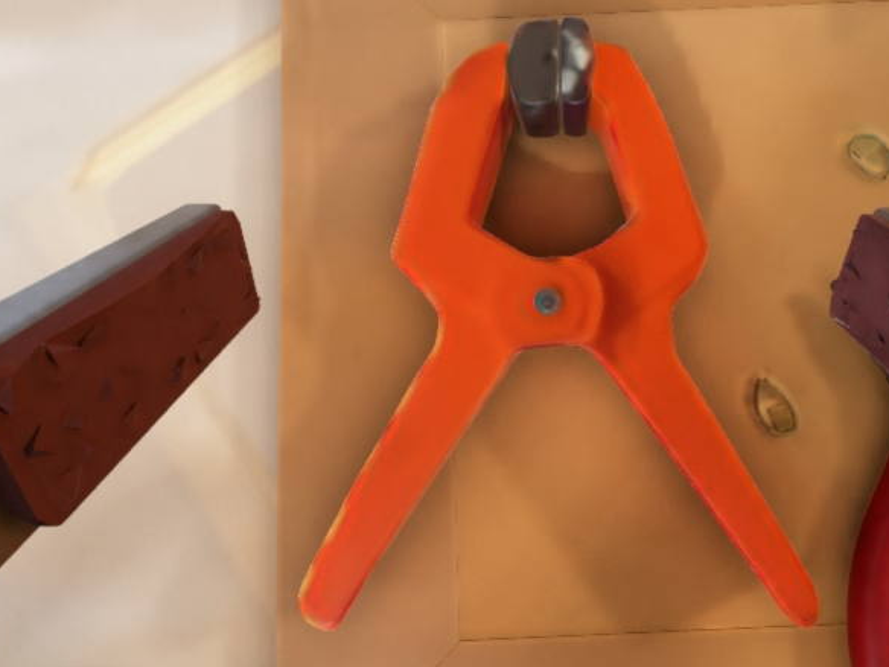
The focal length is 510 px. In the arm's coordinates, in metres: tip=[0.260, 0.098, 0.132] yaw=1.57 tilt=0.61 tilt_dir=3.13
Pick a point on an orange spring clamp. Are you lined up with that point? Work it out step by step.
Orange spring clamp: at (624, 274)
Where the gripper would land if lowered straight down: (536, 294)
Error right in the image: about 0.022 m
Error up in the image: about 0.005 m
Image right, in the arm's axes = (cos(yaw), sin(yaw)) = (cos(1.57), sin(1.57)) = (0.001, 1.000)
Image up, in the arm's axes = (-sin(yaw), cos(yaw)) = (-1.000, 0.001)
Move = error right * image right + error up * image up = 0.022 * (0.001, 1.000) + 0.005 * (-1.000, 0.001) = (-0.005, 0.022) m
Goal = tip + move = (0.260, 0.098) + (-0.005, 0.022) = (0.255, 0.120) m
Distance to move = sqrt((-0.005)^2 + 0.022^2) = 0.023 m
Lined up (within 0.02 m)? 0.023 >= 0.02, so no
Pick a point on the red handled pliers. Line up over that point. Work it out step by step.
Red handled pliers: at (871, 591)
Where the gripper would land if lowered straight down: (536, 294)
Error right in the image: about 0.083 m
Error up in the image: about -0.071 m
Image right, in the arm's axes = (cos(yaw), sin(yaw)) = (cos(1.57), sin(1.57)) = (0.001, 1.000)
Image up, in the arm's axes = (-sin(yaw), cos(yaw)) = (-1.000, 0.001)
Move = error right * image right + error up * image up = 0.083 * (0.001, 1.000) + (-0.071) * (-1.000, 0.001) = (0.071, 0.083) m
Goal = tip + move = (0.260, 0.098) + (0.071, 0.083) = (0.331, 0.181) m
Distance to move = sqrt(0.071^2 + 0.083^2) = 0.109 m
Lined up to begin with (within 0.02 m)? 0.109 >= 0.02, so no
